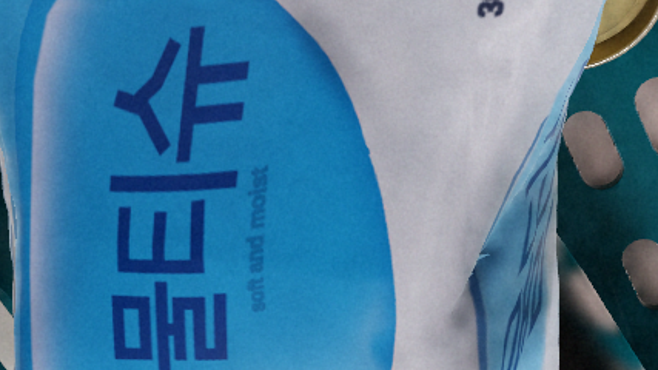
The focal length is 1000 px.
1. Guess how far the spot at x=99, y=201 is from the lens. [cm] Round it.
11 centimetres
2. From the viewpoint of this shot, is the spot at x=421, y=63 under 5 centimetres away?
no
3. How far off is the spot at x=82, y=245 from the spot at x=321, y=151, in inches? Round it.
1 inch
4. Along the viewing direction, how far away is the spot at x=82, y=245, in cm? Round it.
11 centimetres
